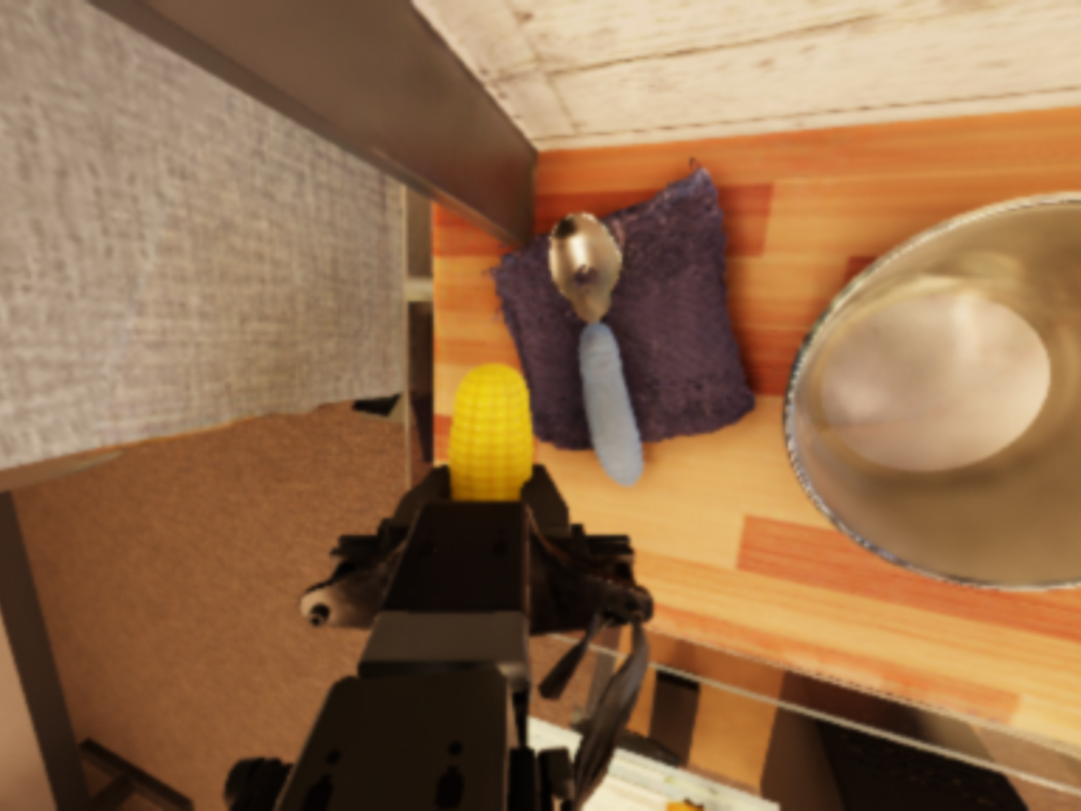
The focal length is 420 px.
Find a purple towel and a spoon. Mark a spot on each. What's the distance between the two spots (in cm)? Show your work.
Purple towel: at (668, 274), depth ≈ 18.2 cm
Spoon: at (626, 446), depth ≈ 19.7 cm
Gap across the image ≈ 7.7 cm
Depth gap = 19.7 − 18.2 = 1.5 cm
Distance = √(gap across the image² + depth gap²) = √(7.7² + 1.5²) = 7.8 cm
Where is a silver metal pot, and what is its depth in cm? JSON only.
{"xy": [983, 333], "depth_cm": 15.8}
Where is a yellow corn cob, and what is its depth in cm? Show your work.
Position in the image: (488, 401)
Edge pixels: (450, 432), (532, 432)
Size in the image = 532 − 450 = 82 px
Actual size ≈ 3.0 cm
Distance from the camera = focal length × actual size / size in the image = 420 × 3.0 / 82 = 15.4 cm
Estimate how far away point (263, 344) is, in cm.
18.3
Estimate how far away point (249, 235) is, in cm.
17.3
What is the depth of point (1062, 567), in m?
0.133
